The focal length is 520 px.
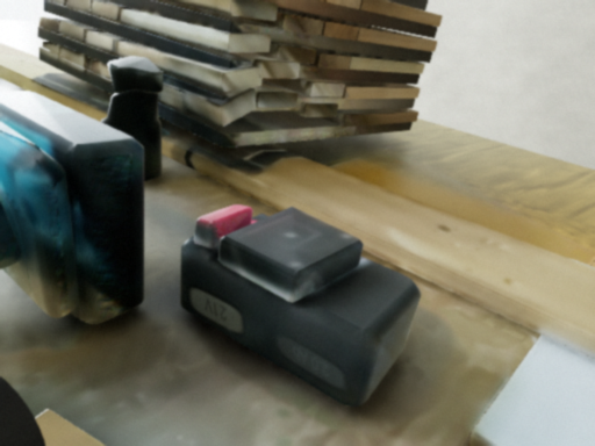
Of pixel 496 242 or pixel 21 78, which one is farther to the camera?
pixel 21 78

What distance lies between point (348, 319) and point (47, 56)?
1.562ft

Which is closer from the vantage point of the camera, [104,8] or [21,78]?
[104,8]

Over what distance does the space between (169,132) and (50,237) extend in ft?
0.867

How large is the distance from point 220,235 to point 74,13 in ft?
1.257

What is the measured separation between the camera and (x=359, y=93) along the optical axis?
49.6 cm

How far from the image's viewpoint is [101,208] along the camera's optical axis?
0.206 m

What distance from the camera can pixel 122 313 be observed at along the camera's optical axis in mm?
237

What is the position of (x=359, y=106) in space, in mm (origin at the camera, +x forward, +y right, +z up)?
(506, 61, 114)

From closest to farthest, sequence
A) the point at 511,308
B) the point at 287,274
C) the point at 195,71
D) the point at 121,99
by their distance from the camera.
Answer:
1. the point at 287,274
2. the point at 511,308
3. the point at 121,99
4. the point at 195,71

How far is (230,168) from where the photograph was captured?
1.303 ft

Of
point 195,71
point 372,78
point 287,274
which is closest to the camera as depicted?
point 287,274

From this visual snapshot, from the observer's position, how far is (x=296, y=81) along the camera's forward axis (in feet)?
1.465

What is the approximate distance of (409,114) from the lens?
0.578 metres

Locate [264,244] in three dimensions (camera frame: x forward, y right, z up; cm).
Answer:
(21.2, -1.4, -0.9)

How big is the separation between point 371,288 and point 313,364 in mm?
39

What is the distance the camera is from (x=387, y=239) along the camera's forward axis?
1.064 ft

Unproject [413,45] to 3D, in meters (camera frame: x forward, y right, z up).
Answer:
(0.536, 0.119, 0.183)

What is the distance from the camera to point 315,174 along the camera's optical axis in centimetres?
38.9

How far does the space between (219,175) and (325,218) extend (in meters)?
0.101

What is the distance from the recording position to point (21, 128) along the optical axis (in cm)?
21.3

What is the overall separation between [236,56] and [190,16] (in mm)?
45
